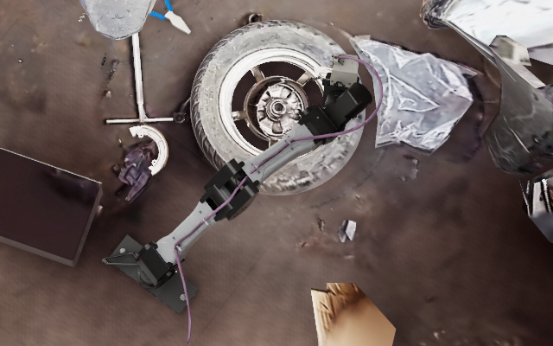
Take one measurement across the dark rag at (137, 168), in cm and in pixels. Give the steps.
Real size ≈ 14.8 cm
Edge pixels: (126, 200), (147, 142)
Size in the image = √((147 − 126)² + (200 − 142)²) = 62 px
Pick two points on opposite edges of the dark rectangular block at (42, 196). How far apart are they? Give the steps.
Real size ≈ 20.3 cm
Edge pixels: (24, 249), (53, 166)
Size in the image = √((53 − 24)² + (249 − 166)²) = 88 px
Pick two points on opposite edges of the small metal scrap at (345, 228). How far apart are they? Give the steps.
Real size ≈ 5.3 cm
Edge pixels: (344, 242), (347, 219)
Size in the image = √((347 − 344)² + (242 − 219)²) = 23 px
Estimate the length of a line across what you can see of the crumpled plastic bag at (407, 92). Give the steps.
Real size ≈ 22.9 cm
Edge pixels: (399, 145), (414, 52)
Size in the image = √((414 − 399)² + (145 − 52)²) = 94 px
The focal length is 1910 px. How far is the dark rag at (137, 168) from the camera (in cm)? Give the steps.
Depth = focal length × real size / size in the image = 1910 × 14.8 / 62 = 455.9 cm
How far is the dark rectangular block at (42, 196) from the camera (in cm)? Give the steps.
Depth = focal length × real size / size in the image = 1910 × 20.3 / 88 = 440.6 cm
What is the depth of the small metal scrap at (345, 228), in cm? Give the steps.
Depth = focal length × real size / size in the image = 1910 × 5.3 / 23 = 440.1 cm
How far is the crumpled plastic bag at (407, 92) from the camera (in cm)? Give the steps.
Depth = focal length × real size / size in the image = 1910 × 22.9 / 94 = 465.3 cm
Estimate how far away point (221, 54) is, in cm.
439.0
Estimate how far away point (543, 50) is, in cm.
405.7
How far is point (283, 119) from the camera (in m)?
4.478
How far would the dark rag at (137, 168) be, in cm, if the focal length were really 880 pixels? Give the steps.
Depth = focal length × real size / size in the image = 880 × 14.8 / 62 = 210.1 cm
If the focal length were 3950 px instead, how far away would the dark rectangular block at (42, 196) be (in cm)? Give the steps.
Depth = focal length × real size / size in the image = 3950 × 20.3 / 88 = 911.2 cm
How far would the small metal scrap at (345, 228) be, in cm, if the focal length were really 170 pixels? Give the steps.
Depth = focal length × real size / size in the image = 170 × 5.3 / 23 = 39.2 cm
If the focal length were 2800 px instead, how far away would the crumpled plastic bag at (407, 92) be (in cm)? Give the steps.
Depth = focal length × real size / size in the image = 2800 × 22.9 / 94 = 682.1 cm
